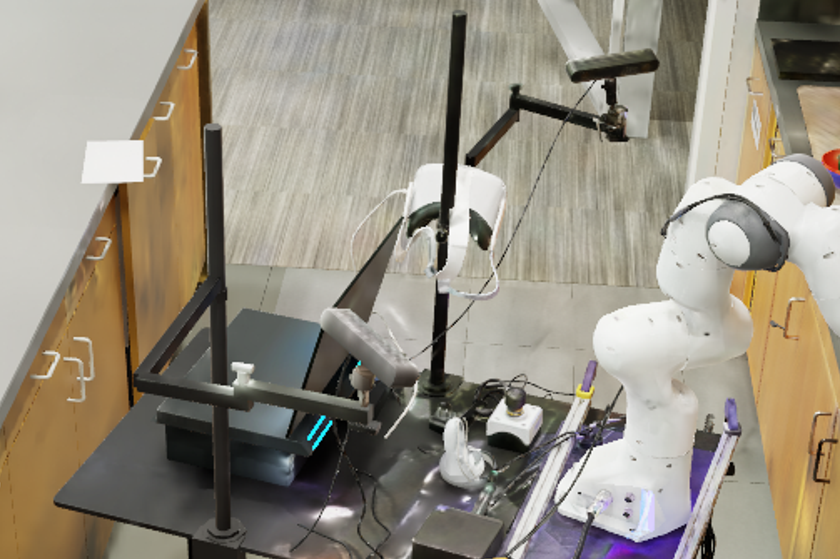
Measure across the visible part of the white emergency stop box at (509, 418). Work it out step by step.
True size: about 9.0 cm
Edges: (494, 411), (539, 433)
Apparent size = sqrt((539 - 494)^2 + (433 - 411)^2) = 50 px
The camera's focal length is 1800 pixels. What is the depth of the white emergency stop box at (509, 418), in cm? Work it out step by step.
Distance = focal length * true size / apparent size = 1800 * 9.0 / 50 = 324.0 cm
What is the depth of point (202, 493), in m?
2.999
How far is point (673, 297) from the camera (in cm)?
264.6
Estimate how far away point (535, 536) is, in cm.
290.1
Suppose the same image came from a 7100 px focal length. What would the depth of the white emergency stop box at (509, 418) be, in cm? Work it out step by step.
Distance = focal length * true size / apparent size = 7100 * 9.0 / 50 = 1278.0 cm
